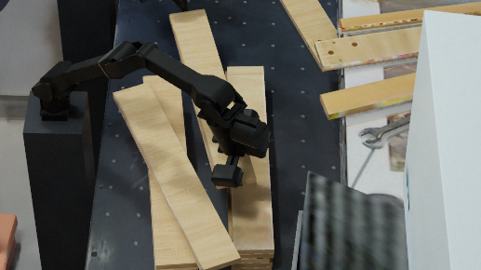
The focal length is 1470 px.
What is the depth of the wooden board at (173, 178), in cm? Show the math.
Actual size ~ 9.2 cm
Endpoints: (158, 186), (193, 169)
Size in the image = sqrt((193 - 158)**2 + (186 - 169)**2) = 39 px
Depth = focal length * actual size / size in the image = 1470 * 9.2 / 39 = 346.8 cm
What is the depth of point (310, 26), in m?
3.821
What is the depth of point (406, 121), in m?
3.423
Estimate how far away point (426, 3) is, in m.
3.729
